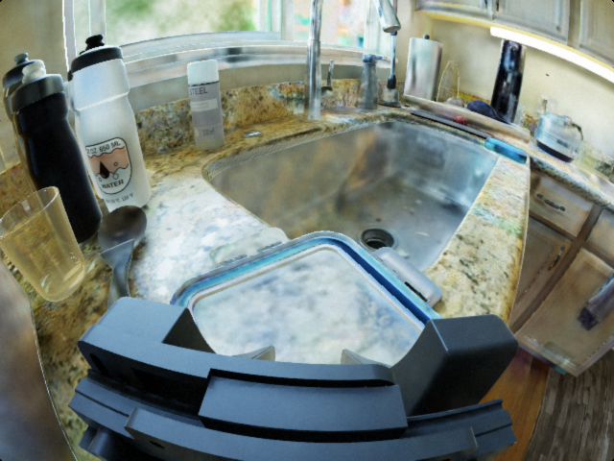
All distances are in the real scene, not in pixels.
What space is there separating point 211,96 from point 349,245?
0.379 meters

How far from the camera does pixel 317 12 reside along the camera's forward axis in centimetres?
48.2

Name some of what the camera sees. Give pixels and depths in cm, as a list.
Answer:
- kitchen appliance (550, 135): 66.1 cm
- white water bottle (106, 81): 19.8 cm
- metal soap dispenser (364, 95): 80.1 cm
- cabinet door (577, 345): 65.8 cm
- drinking glass (49, 261): 15.0 cm

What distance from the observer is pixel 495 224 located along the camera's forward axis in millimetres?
294

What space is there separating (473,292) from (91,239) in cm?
42.8

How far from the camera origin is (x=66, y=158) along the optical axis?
0.635ft

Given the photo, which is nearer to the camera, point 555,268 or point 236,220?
point 236,220

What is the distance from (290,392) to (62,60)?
59.0cm

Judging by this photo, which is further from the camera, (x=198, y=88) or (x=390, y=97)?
(x=390, y=97)

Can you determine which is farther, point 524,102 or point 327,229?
point 524,102

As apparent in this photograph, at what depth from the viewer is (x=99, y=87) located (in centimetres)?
19.4

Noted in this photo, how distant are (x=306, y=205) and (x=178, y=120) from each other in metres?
0.388

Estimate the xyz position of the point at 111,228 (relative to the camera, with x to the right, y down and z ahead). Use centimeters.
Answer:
(-23.0, -0.3, 25.1)

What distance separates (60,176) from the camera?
19.2cm

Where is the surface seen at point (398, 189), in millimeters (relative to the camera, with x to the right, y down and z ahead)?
(323, -144, 885)

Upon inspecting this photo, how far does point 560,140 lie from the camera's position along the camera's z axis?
2.053ft

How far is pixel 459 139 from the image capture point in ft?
2.382

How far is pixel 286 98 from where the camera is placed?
0.661 m
